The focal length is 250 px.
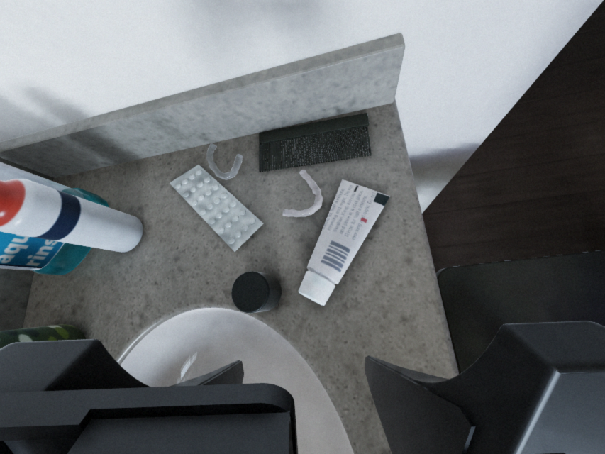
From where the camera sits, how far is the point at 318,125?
0.327 m

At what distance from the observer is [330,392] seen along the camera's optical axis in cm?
25.1

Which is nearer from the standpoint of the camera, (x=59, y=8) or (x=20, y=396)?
(x=20, y=396)

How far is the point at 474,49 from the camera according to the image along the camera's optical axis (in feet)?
0.911

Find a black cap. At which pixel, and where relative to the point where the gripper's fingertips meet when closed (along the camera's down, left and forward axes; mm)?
[260,296], offset (-13, 43, 97)

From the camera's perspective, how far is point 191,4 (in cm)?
20.9

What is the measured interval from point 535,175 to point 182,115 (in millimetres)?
1348

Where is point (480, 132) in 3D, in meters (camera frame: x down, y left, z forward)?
(-0.163, -0.306, 0.433)

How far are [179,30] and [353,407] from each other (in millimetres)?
397

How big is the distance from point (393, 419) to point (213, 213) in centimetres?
29.0

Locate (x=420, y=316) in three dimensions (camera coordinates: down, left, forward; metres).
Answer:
(0.091, -0.118, 0.252)

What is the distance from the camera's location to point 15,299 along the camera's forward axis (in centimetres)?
34.2

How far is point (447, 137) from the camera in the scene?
1.445 feet

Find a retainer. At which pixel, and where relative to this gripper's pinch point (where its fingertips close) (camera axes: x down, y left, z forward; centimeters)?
[318,196], offset (-11.9, -1.8, 14.9)

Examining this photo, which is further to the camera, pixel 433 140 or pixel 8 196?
pixel 433 140

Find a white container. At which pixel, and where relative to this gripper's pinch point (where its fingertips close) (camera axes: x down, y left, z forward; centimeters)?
[43,203], offset (-10.5, 25.2, 8.5)

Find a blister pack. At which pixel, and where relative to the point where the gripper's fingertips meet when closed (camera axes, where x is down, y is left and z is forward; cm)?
(187, 185), offset (-14.1, 16.6, 20.0)

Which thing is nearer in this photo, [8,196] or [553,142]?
[8,196]

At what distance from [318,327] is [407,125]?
33.5 centimetres

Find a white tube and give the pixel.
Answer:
[332, 255]

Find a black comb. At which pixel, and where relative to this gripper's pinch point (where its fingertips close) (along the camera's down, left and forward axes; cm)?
(306, 130), offset (-21.0, -0.4, 18.1)

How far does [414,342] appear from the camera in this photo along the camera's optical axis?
24.8 cm

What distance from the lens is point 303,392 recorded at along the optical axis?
0.351 m
